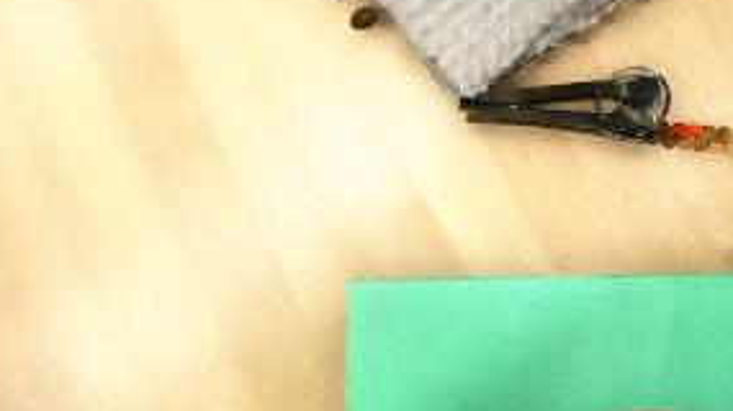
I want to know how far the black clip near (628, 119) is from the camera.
About 6.7 in.
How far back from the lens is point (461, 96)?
About 7.1 in.
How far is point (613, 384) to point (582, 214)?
About 2.4 in.
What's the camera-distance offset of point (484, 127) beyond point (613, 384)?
About 2.1 in.
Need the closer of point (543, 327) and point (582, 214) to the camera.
Point (543, 327).
